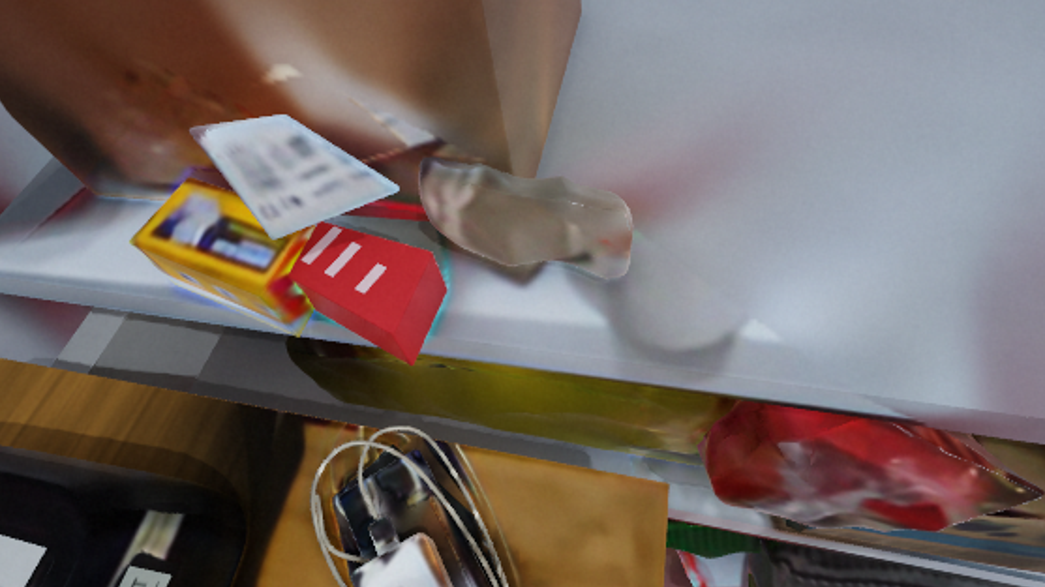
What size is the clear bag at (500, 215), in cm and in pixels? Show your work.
Real size ~ 10.9 cm
Endpoints: (422, 203), (632, 236)
Size in pixels = sqrt((632 - 422)**2 + (236 - 203)**2) = 213 px
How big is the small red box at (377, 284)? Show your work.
Real size ~ 8.3 cm
Endpoints: (306, 243), (434, 316)
Size in pixels = sqrt((434 - 306)**2 + (316 - 243)**2) = 147 px
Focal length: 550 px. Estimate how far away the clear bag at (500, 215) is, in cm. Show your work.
Distance = focal length * real size / size in pixels = 550 * 10.9 / 213 = 28.1 cm
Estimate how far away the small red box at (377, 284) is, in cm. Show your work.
Distance = focal length * real size / size in pixels = 550 * 8.3 / 147 = 31.1 cm
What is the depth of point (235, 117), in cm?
31.2
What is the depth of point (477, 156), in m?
0.293
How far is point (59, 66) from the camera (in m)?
0.312
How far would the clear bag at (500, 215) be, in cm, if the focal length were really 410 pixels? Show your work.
Distance = focal length * real size / size in pixels = 410 * 10.9 / 213 = 21.0 cm
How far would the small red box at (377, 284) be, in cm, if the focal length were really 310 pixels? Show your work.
Distance = focal length * real size / size in pixels = 310 * 8.3 / 147 = 17.5 cm
